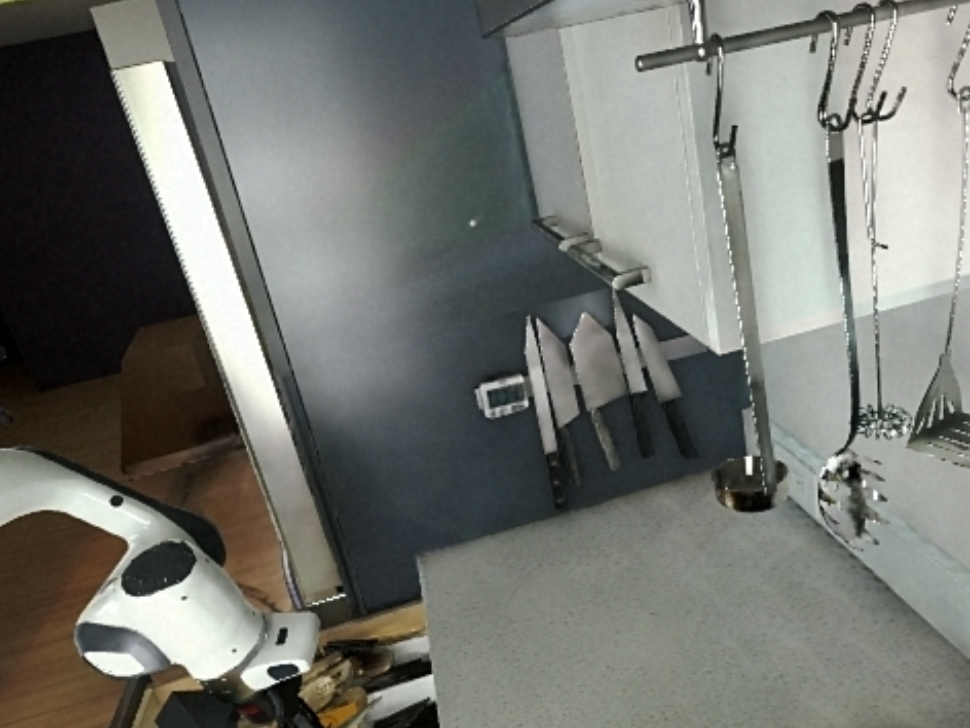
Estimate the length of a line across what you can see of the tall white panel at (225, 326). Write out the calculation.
Real span ~ 87.2 cm
Edges: (136, 63), (316, 592)
Span in pixels = sqrt((316 - 136)**2 + (592 - 63)**2) = 559 px
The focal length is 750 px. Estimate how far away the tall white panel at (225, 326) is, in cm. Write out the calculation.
Distance = focal length * real span / span in pixels = 750 * 87.2 / 559 = 117.0 cm
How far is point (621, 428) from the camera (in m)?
1.320
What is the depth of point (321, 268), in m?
1.132
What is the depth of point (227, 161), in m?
1.069
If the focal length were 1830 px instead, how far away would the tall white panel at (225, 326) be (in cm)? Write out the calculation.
Distance = focal length * real span / span in pixels = 1830 * 87.2 / 559 = 285.5 cm
